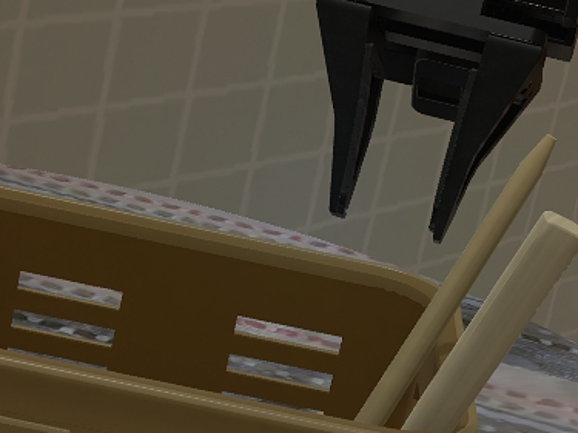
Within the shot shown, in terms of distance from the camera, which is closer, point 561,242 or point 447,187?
point 561,242

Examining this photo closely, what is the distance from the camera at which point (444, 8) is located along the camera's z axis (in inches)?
28.29

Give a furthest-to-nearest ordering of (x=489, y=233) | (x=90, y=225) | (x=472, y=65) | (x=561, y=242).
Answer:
(x=472, y=65)
(x=90, y=225)
(x=489, y=233)
(x=561, y=242)

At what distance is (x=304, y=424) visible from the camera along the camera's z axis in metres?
0.321

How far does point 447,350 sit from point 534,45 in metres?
0.361

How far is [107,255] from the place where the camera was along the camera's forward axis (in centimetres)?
40.7

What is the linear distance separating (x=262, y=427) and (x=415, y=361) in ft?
0.165

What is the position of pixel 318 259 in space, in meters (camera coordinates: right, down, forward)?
(0.006, 0.009, 0.406)

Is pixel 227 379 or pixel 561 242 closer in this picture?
pixel 561 242

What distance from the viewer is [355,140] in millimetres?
734

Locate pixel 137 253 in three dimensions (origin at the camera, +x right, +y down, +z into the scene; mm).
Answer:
(-31, 8, 406)

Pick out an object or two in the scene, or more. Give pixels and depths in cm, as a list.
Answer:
- chopstick [518, 308]: 31.5 cm

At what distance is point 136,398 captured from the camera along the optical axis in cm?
32.1

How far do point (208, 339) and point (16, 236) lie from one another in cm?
4.5

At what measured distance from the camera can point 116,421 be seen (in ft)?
1.066

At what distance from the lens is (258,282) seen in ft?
1.336

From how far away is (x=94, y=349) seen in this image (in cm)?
41.3

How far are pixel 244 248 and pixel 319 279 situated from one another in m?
0.017
